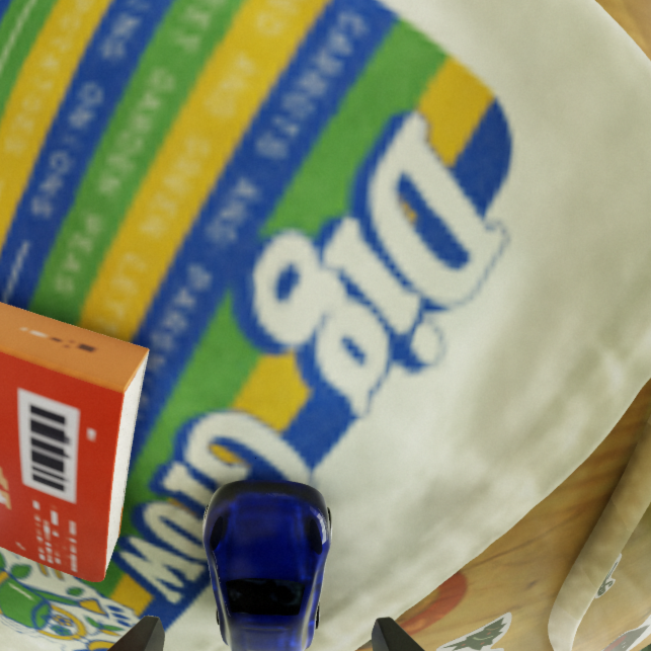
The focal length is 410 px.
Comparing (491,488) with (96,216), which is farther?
(491,488)

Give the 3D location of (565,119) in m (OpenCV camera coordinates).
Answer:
(0.058, -0.049, 0.079)

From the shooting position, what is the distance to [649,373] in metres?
0.090

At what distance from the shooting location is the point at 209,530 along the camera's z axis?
8.8cm

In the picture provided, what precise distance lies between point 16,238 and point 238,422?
67mm

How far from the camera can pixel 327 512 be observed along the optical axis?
0.095 metres

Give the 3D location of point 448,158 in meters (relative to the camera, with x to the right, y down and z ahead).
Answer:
(0.027, -0.036, 0.081)

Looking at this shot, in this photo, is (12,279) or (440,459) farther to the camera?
(440,459)

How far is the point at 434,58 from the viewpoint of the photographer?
7.1 cm

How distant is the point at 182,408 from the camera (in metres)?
0.086

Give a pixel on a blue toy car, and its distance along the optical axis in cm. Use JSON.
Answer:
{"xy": [251, 581], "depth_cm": 8.9}

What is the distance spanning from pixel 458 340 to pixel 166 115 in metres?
0.080

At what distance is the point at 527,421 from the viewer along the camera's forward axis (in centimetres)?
10.0

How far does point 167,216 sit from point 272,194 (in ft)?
0.072

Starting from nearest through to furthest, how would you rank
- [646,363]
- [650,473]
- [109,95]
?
[109,95] → [646,363] → [650,473]

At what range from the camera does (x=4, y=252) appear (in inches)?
2.85

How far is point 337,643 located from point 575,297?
5.62 inches

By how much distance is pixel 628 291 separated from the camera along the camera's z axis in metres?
0.089
